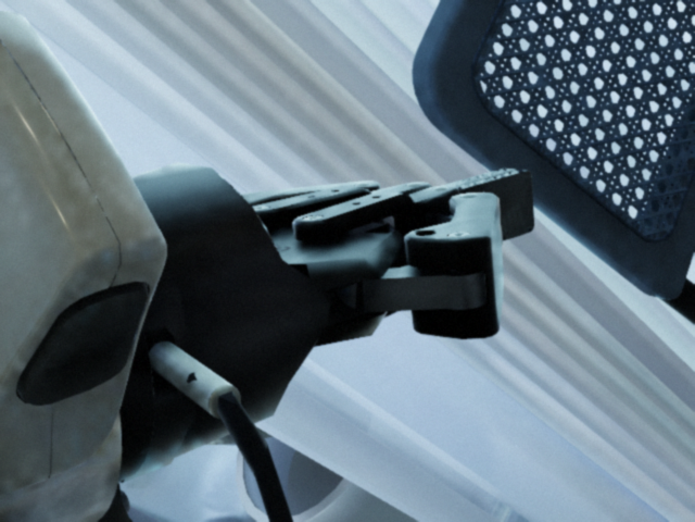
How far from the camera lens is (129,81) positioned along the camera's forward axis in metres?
0.725

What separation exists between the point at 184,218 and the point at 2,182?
74 mm

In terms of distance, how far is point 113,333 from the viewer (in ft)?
0.689

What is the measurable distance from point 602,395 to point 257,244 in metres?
0.820

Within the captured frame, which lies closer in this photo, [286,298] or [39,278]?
[39,278]

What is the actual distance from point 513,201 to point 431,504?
787 mm

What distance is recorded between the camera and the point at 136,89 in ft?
2.402

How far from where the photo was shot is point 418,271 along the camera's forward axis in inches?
11.33

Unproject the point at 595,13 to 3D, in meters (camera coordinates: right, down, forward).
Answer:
(0.173, -0.172, 0.763)

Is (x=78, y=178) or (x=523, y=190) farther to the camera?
(x=523, y=190)

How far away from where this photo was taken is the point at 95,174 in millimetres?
195

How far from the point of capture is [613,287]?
1.139 metres

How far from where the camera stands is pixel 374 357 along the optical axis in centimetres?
89.6

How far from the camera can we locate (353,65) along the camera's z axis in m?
0.862

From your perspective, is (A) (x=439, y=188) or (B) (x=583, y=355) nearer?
(A) (x=439, y=188)

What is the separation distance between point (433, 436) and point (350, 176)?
0.284 meters

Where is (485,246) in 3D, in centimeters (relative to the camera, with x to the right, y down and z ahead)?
(3.5, -0.4, 27.8)

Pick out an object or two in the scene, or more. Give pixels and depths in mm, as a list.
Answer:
- chair [459,63]: 707 mm
